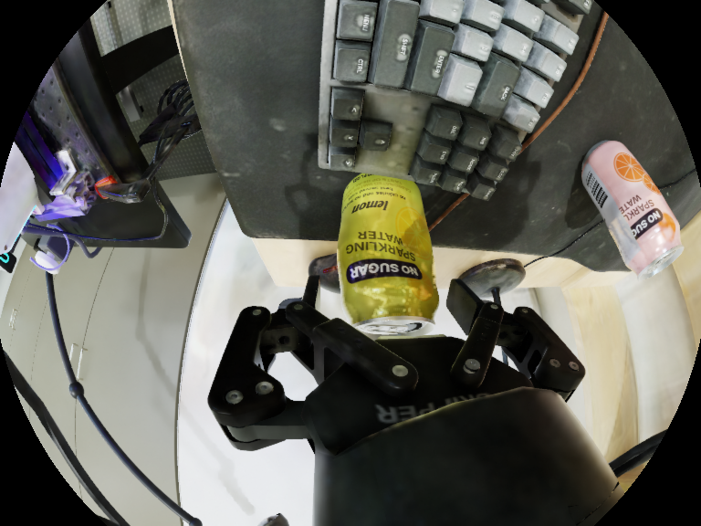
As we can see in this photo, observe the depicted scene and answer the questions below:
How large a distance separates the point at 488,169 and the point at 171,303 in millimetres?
933

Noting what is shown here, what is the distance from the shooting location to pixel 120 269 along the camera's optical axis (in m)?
0.744

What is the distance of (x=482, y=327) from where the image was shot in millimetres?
90

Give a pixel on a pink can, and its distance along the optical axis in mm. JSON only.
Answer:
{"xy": [616, 194], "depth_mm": 108}

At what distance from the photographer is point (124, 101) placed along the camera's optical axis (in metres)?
0.553

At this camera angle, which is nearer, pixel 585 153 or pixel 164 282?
pixel 585 153

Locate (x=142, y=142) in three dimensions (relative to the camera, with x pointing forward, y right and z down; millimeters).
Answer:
(242, -307, -177)

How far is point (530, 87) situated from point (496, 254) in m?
0.257

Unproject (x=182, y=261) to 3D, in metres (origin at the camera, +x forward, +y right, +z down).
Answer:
(0.782, -0.635, -0.005)

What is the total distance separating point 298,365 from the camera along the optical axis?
2.075ft

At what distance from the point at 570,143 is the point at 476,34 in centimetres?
14.8

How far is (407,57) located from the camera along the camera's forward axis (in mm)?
88

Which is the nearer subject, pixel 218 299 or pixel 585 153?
pixel 585 153

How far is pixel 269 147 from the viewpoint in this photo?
16.7 centimetres

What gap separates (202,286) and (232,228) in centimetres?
24.9

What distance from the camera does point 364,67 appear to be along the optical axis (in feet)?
0.310

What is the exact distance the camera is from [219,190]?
3.175ft

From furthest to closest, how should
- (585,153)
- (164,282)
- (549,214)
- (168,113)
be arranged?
(164,282), (168,113), (549,214), (585,153)
